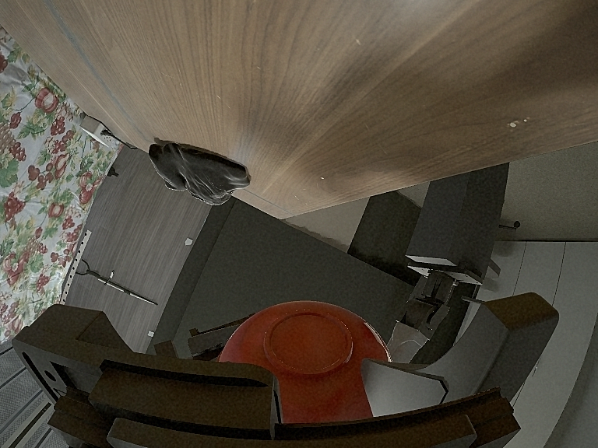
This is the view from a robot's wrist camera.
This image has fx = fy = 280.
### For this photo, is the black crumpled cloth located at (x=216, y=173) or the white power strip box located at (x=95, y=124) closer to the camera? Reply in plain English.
Should be the black crumpled cloth.

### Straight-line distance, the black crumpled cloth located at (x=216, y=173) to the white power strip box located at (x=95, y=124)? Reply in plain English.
My estimate is 52.5 cm.

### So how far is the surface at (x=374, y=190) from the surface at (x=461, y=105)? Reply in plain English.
Around 20.1 cm, point to point.

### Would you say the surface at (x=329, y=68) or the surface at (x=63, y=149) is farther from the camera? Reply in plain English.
Probably the surface at (x=63, y=149).

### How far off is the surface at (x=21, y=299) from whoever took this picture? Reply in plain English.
61.3 cm or so.

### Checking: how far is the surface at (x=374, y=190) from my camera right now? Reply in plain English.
It's 34.0 cm away.

